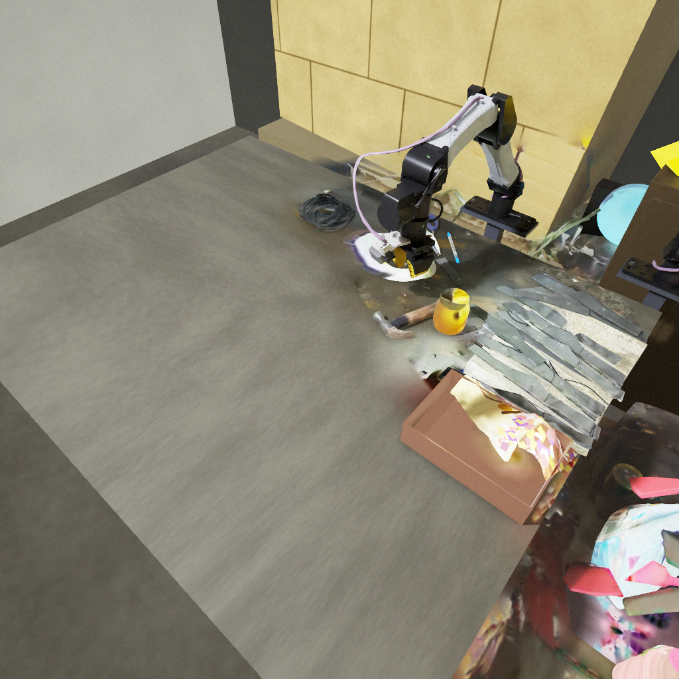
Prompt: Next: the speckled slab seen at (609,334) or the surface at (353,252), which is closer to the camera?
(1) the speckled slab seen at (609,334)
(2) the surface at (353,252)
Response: 1

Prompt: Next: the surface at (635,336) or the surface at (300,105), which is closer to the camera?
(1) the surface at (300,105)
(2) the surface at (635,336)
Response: 2

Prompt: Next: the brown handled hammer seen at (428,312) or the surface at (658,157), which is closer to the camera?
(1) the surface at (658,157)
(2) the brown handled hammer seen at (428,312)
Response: 2

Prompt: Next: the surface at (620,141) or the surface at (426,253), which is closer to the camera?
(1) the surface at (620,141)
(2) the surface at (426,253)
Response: 2

